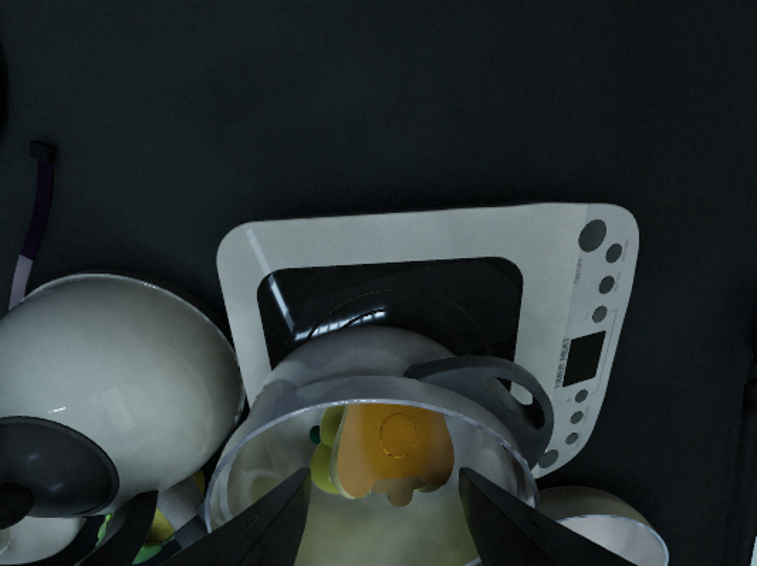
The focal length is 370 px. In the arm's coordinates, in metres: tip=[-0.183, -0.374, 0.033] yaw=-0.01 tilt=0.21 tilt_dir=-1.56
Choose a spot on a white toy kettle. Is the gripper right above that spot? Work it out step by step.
White toy kettle: pixel (88, 336)
Spot straight below the gripper: (383, 437)
Gap right in the image ~ -0.122 m
Gap up in the image ~ 0.048 m
Image right, in the arm's axes = (cos(yaw), sin(yaw)) = (cos(-0.01), sin(-0.01)) = (1.000, -0.010)
Image up, in the arm's axes = (-sin(yaw), cos(yaw)) = (0.010, 1.000)
Move = gap right * image right + gap up * image up = -0.122 * (1.000, -0.010) + 0.048 * (0.010, 1.000) = (-0.122, 0.049) m
Goal = tip + move = (-0.183, -0.374) + (-0.122, 0.049) = (-0.305, -0.325) m
Length of the move = sqrt((-0.122)**2 + 0.049**2) = 0.131 m
Lined up (within 0.02 m)? 0.131 >= 0.02, so no
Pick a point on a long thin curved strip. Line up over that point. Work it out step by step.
Long thin curved strip: pixel (17, 292)
Spot straight below the gripper: (383, 437)
Gap right in the image ~ -0.189 m
Gap up in the image ~ 0.047 m
Image right, in the arm's axes = (cos(yaw), sin(yaw)) = (cos(-0.01), sin(-0.01)) = (1.000, -0.010)
Image up, in the arm's axes = (-sin(yaw), cos(yaw)) = (0.010, 1.000)
Move = gap right * image right + gap up * image up = -0.189 * (1.000, -0.010) + 0.047 * (0.010, 1.000) = (-0.189, 0.049) m
Goal = tip + move = (-0.183, -0.374) + (-0.189, 0.049) = (-0.372, -0.325) m
Length of the move = sqrt((-0.189)**2 + 0.049**2) = 0.195 m
Lined up already (within 0.02 m)? 0.195 >= 0.02, so no
